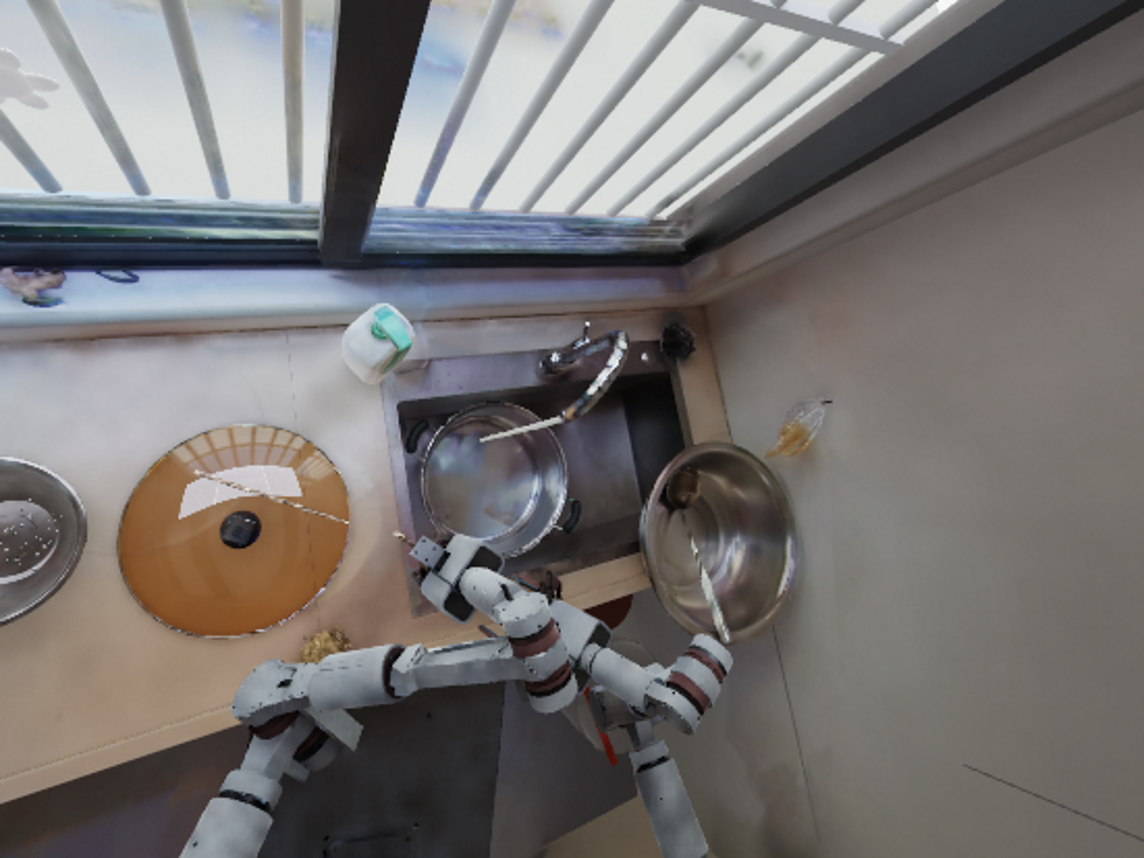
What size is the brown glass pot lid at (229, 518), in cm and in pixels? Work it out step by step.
Real size ≈ 31.4 cm
Edges: (201, 433), (266, 629)
Size in pixels = √((266 − 201)² + (629 − 433)²) = 206 px
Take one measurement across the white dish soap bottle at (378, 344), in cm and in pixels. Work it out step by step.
Real size ≈ 9.1 cm
Edges: (355, 321), (398, 364)
Size in pixels = √((398 − 355)² + (364 − 321)²) = 61 px
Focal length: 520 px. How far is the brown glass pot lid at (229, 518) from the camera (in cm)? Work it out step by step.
Distance from the camera = focal length × real size ÷ size in pixels = 520 × 31.4 ÷ 206 = 79.3 cm
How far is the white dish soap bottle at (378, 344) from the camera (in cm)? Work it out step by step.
Distance from the camera = focal length × real size ÷ size in pixels = 520 × 9.1 ÷ 61 = 77.6 cm
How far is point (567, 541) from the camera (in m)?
1.167
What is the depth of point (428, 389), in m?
0.967
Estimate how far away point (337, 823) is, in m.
1.102
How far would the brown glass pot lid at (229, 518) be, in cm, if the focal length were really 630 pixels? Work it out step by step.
Distance from the camera = focal length × real size ÷ size in pixels = 630 × 31.4 ÷ 206 = 96.0 cm
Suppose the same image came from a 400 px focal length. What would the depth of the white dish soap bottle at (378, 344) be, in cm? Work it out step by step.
Distance from the camera = focal length × real size ÷ size in pixels = 400 × 9.1 ÷ 61 = 59.7 cm
